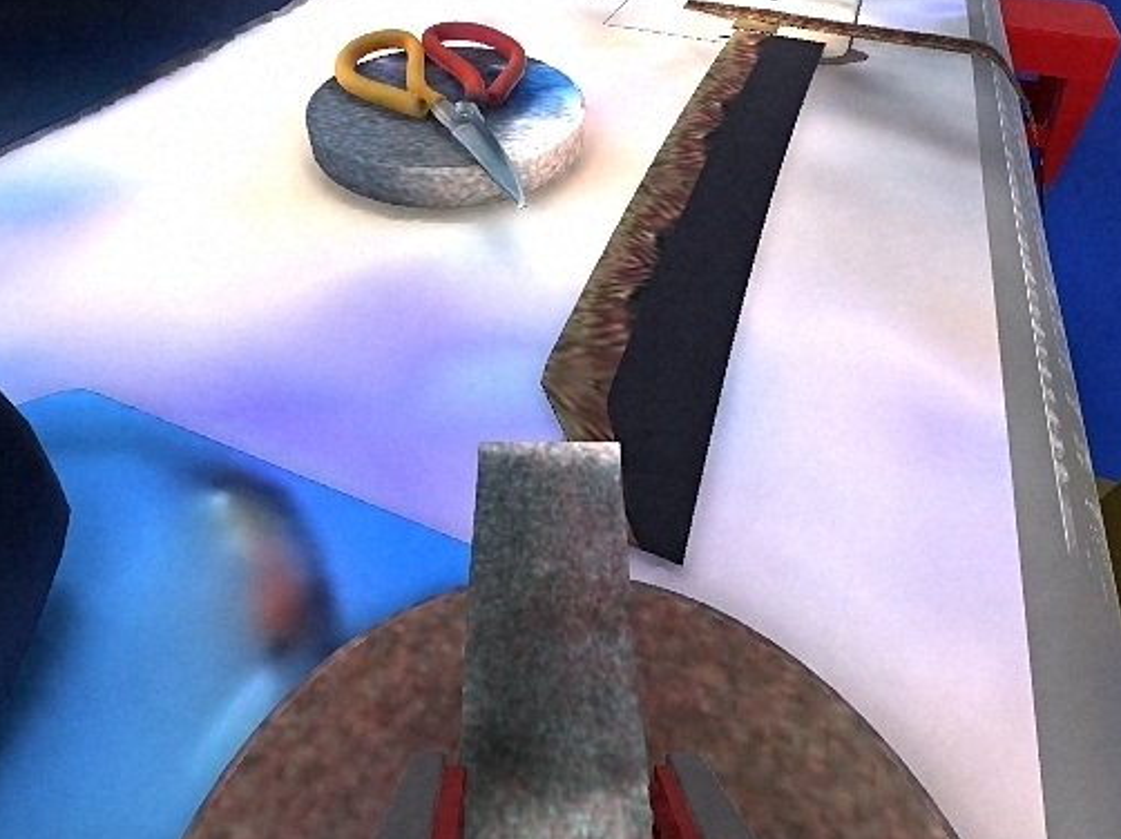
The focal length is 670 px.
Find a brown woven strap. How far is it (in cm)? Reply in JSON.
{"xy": [711, 5], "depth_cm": 52.7}
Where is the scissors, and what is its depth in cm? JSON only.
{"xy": [467, 132], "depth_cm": 32.3}
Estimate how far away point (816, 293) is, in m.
0.284
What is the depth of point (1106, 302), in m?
1.406
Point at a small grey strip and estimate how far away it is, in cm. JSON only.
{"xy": [575, 786], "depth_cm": 9.2}
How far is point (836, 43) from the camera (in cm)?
47.9
